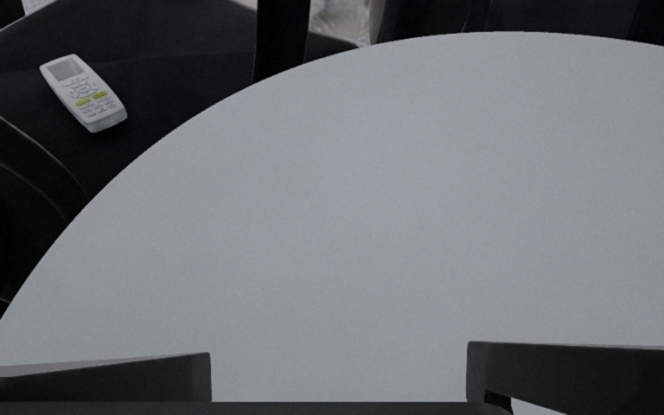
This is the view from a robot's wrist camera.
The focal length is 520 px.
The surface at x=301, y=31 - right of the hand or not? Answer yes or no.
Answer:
no
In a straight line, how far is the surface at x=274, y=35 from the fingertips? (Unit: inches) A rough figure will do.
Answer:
16 inches
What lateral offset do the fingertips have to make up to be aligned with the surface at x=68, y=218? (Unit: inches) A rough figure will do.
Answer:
9 inches to the left
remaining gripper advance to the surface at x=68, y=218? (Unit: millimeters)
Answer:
305 millimeters
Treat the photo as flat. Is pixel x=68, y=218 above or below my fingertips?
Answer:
above
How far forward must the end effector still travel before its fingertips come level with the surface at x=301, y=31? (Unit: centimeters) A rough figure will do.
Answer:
39 centimeters
